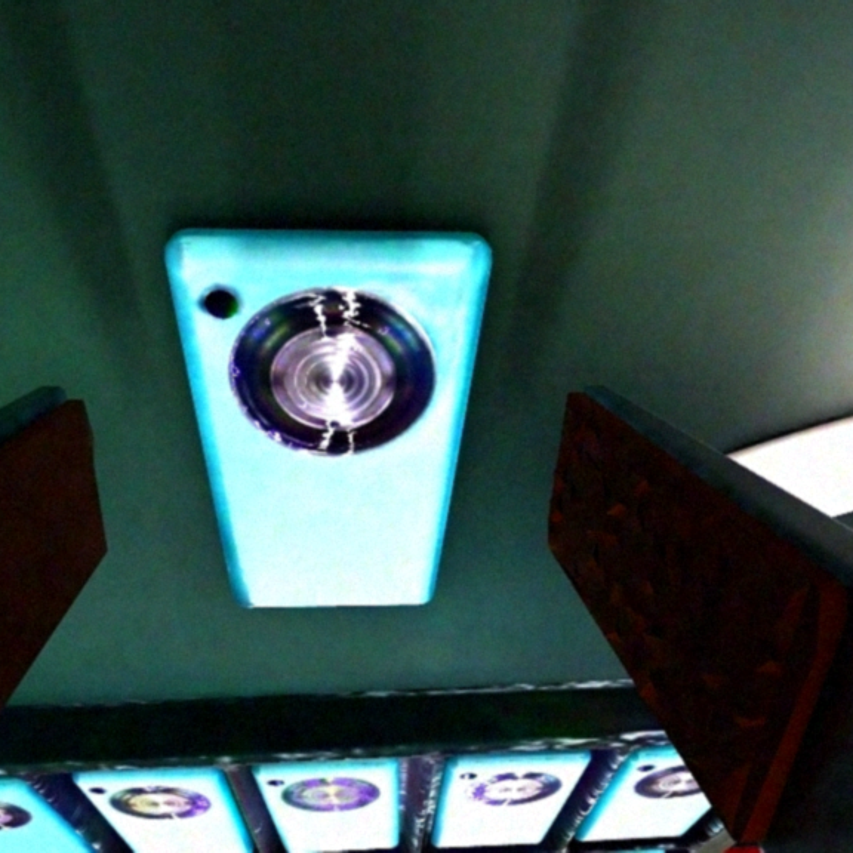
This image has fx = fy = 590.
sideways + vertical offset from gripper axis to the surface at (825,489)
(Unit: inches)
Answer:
Move the gripper 4.7 in right and 1.1 in down.
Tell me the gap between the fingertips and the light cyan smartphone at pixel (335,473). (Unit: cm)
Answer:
4.1 cm from the fingertips.
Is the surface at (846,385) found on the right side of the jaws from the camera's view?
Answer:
yes
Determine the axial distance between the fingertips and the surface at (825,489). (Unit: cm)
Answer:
The surface at (825,489): 4.4 cm.
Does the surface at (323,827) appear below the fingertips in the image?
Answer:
Yes.
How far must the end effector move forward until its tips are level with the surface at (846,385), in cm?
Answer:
Estimated 3.8 cm.
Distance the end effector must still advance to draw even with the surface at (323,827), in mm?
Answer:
Roughly 104 mm.
